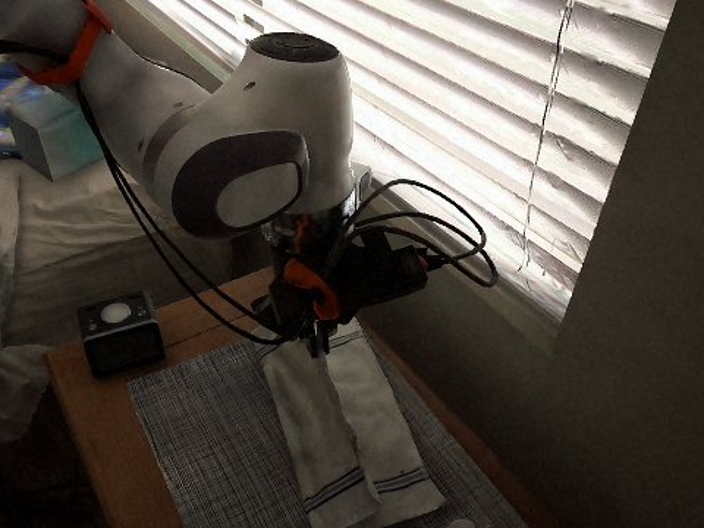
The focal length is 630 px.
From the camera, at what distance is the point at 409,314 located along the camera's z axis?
3.219 ft

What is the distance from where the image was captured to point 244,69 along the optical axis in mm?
453

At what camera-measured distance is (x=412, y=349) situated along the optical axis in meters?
1.01

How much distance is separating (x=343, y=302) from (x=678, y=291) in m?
0.30

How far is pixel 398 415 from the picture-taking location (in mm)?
791

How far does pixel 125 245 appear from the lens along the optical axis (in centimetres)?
112.6

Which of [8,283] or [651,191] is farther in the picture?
[8,283]

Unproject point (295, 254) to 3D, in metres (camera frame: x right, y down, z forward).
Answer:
(-0.051, -0.009, 0.564)

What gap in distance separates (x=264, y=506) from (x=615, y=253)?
45.6cm

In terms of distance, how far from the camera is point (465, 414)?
943 mm

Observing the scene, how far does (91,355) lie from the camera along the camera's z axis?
80.0 centimetres

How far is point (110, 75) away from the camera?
0.47m

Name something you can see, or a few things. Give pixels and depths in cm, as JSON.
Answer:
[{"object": "black alarm clock", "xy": [137, 345], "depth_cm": 82.2}]

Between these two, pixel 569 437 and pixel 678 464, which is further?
pixel 569 437

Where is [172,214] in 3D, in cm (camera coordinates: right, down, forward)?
(-13.0, -3.6, 45.0)

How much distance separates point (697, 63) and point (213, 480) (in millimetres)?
625

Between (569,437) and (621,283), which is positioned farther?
(569,437)

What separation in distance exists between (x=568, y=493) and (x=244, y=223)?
0.58 meters
